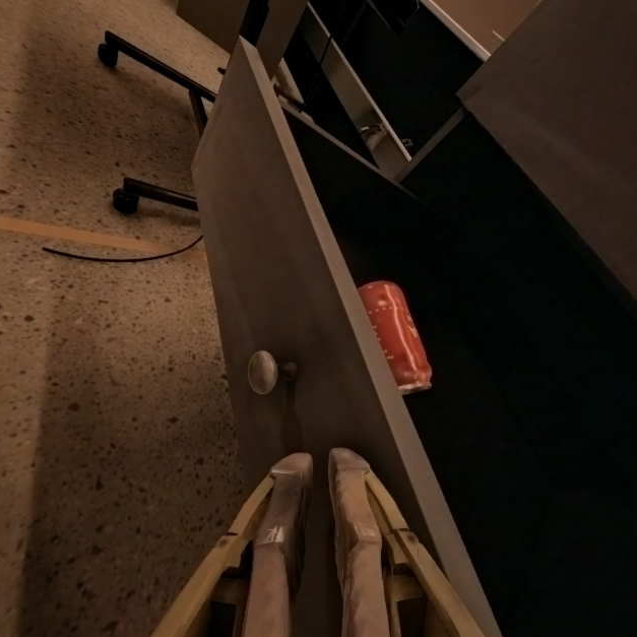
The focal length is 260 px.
camera depth of the spot at pixel <77, 559> (inches) = 14.4
the spot at pixel <386, 112> distance from the spot at pixel <143, 187> (inches) = 49.3
spatial distance the spot at pixel <190, 532> to the spot at pixel <264, 542> (inches) = 20.4
closer one (the spot at pixel <190, 532>, the spot at pixel <254, 487>) = spot at pixel <254, 487>
distance to the spot at pixel <143, 187> minus distance to the spot at pixel <264, 542> (inches) = 21.5
closer: the spot at pixel <151, 354> or the spot at pixel <386, 112> = spot at pixel <151, 354>
dist the spot at pixel <151, 354> to the spot at pixel <77, 559> (inches) = 12.3
